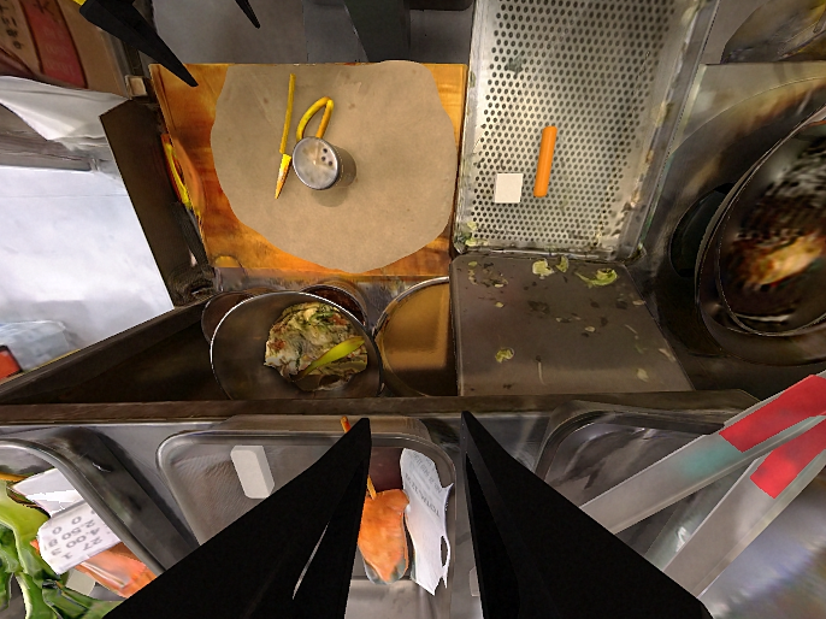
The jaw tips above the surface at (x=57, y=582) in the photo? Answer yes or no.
Yes.
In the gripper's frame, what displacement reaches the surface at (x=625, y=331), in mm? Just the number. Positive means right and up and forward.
(282, -91, 274)
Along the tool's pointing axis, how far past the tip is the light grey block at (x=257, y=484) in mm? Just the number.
86
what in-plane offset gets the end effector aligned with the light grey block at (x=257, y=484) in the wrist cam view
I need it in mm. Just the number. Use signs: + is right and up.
(-140, -146)
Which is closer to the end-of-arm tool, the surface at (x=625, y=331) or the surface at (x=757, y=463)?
surface at (x=757, y=463)
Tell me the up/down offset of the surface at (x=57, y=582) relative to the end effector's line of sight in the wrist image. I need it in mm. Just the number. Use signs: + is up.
-226
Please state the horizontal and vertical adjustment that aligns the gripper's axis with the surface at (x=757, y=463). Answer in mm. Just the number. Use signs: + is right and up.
(237, -90)
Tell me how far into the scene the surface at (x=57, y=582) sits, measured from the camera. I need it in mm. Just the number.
250
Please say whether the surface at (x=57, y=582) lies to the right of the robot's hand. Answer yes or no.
No.
